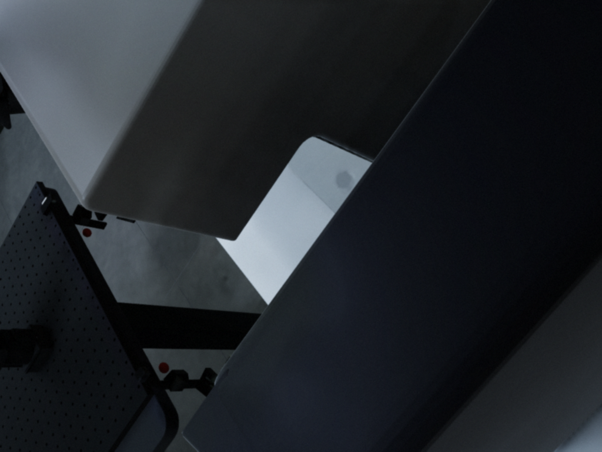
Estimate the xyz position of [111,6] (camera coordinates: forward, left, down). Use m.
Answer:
(0.360, 0.109, -0.126)

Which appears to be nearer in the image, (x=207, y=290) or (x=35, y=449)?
(x=35, y=449)

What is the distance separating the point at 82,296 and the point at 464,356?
96.4 centimetres

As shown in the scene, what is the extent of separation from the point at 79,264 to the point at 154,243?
117.3 cm

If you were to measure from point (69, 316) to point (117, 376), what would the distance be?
182mm

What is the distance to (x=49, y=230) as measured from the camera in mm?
1204

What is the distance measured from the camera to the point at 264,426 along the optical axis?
0.30 m

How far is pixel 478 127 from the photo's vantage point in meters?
0.26

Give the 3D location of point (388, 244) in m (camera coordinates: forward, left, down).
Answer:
(0.274, -0.038, 0.008)

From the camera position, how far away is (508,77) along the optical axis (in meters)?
0.25

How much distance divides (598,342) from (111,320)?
33.66 inches

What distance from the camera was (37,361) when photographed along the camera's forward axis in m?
1.12

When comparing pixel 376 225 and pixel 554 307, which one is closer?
pixel 554 307

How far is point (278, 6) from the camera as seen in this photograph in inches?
13.30

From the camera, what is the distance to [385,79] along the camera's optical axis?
0.42m

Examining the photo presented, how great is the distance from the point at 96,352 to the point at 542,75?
3.114ft

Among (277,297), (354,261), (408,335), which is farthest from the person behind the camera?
(277,297)

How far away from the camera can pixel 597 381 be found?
414mm

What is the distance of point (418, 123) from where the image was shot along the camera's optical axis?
27.5 centimetres

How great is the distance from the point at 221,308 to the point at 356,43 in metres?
1.69

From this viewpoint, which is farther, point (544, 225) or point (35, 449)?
point (35, 449)

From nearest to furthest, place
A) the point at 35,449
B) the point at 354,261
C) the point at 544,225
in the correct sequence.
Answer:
the point at 544,225
the point at 354,261
the point at 35,449

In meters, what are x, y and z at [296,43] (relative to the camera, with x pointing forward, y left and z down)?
(0.360, 0.003, -0.105)
